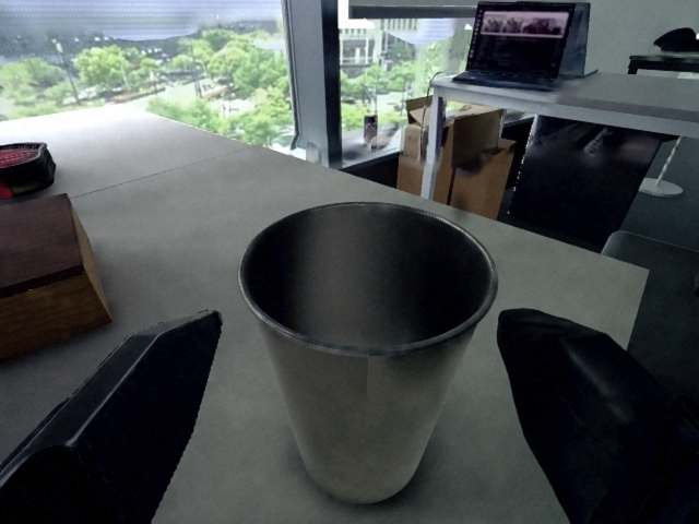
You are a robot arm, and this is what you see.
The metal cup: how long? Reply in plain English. close to 7.3 cm
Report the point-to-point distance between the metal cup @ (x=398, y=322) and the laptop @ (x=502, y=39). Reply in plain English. Somewhere around 136.2 cm.
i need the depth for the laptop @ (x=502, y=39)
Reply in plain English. I'd say 116.1 cm.
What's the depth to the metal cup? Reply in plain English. 12.8 cm, roughly.
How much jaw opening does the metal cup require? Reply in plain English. I'd put it at 5.2 cm.
